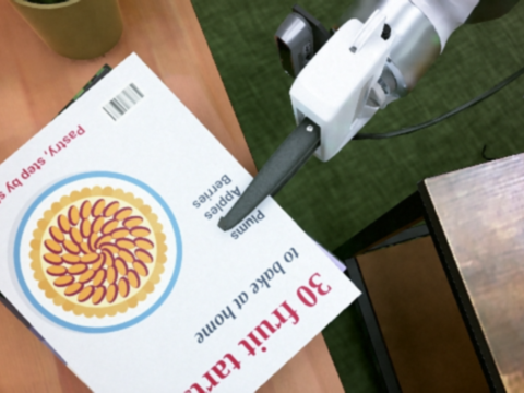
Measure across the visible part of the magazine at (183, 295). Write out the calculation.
Real span ≈ 28.0 cm
Edges: (34, 135), (264, 382)
Apparent span = sqrt((264 - 34)^2 + (382 - 135)^2) = 338 px
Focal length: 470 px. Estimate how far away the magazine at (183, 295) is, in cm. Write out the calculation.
Depth = focal length * real span / apparent span = 470 * 28.0 / 338 = 38.9 cm
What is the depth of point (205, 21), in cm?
104.7
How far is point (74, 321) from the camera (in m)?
0.383
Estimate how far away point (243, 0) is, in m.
1.076
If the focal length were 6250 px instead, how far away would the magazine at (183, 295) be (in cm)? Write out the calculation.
Depth = focal length * real span / apparent span = 6250 * 28.0 / 338 = 517.8 cm
